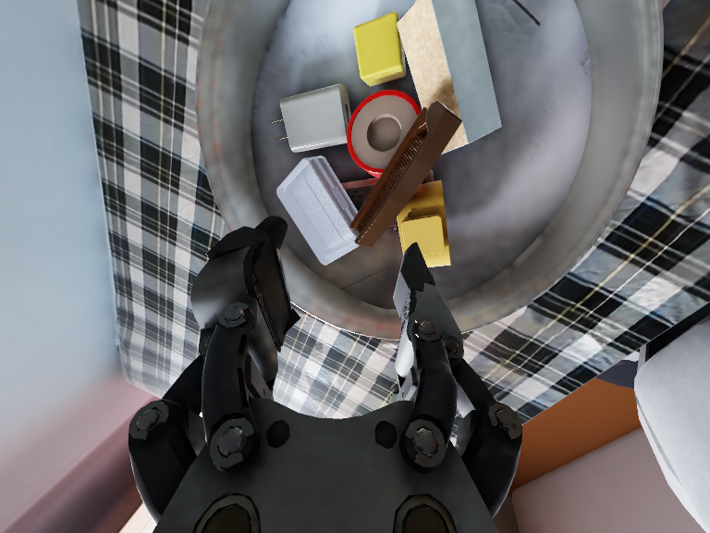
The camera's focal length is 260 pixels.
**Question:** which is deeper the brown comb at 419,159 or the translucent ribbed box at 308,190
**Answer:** the translucent ribbed box

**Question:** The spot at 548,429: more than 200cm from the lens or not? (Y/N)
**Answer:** N

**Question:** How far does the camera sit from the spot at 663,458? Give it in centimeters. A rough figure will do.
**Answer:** around 25cm

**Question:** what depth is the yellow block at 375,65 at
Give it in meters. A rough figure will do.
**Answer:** around 0.16m

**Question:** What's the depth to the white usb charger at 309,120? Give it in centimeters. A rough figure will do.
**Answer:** around 19cm

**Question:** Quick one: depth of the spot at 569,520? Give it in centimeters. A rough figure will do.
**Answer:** around 115cm

